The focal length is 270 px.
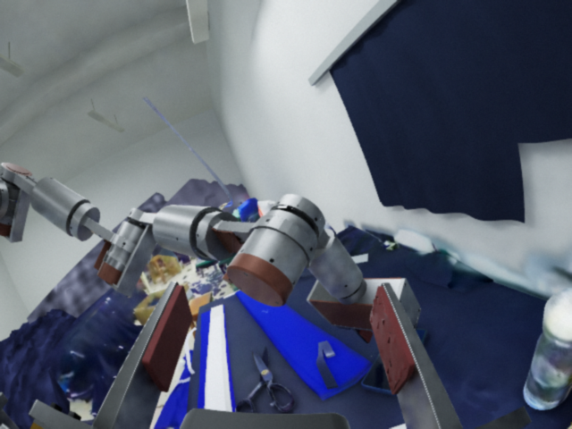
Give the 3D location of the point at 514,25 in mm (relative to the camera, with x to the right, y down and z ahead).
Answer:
(327, -270, 221)

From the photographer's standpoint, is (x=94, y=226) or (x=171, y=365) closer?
(x=171, y=365)

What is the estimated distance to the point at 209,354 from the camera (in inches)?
27.14

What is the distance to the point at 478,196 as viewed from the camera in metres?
0.442

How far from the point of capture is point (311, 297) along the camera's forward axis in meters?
0.402

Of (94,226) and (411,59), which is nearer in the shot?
(94,226)

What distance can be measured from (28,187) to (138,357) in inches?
23.65

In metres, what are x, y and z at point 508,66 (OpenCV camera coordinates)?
(0.332, -0.220, 0.265)

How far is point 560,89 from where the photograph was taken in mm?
207

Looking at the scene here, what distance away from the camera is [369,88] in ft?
2.122

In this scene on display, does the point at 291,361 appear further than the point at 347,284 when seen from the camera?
Yes

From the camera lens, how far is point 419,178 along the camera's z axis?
617 mm

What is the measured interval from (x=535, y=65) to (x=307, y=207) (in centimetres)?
39.0

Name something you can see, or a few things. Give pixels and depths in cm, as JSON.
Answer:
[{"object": "black scissors", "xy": [260, 363], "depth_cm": 58.0}, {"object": "long white strip", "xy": [215, 364], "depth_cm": 63.4}]

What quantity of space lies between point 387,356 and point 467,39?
0.496m

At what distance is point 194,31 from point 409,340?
61.34 inches

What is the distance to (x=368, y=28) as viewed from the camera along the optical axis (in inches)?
20.67

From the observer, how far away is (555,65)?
198mm
